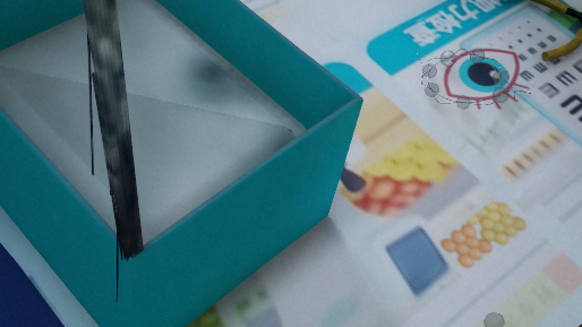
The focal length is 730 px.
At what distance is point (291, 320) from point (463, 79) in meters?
0.260

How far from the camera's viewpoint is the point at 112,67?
217 mm

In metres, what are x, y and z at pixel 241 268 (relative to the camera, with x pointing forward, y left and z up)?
(0.436, 0.030, -0.063)

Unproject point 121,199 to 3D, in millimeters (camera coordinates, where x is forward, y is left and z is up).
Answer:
(283, 66, -14)

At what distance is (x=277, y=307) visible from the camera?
0.446m

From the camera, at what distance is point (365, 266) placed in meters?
0.471

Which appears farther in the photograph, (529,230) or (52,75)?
(529,230)

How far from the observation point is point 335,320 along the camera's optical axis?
17.54 inches

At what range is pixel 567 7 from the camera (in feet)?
2.129

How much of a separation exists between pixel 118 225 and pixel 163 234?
1.34 inches

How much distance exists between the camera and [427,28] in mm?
621

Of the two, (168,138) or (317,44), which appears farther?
(317,44)

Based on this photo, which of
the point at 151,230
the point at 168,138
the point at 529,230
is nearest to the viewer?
the point at 151,230

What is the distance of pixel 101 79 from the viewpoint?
21.9 cm

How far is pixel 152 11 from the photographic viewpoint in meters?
0.462

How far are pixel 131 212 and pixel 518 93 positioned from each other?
390 mm

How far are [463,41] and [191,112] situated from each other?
0.296m

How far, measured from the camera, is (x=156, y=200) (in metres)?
0.376

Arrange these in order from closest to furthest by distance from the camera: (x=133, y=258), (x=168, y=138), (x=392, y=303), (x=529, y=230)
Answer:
1. (x=133, y=258)
2. (x=168, y=138)
3. (x=392, y=303)
4. (x=529, y=230)

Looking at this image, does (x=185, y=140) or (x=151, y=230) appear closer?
(x=151, y=230)

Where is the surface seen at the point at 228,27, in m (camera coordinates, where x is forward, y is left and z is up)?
(0.459, 0.040, 0.086)

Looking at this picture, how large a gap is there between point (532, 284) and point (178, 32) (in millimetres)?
282

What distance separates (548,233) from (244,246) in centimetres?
22.4
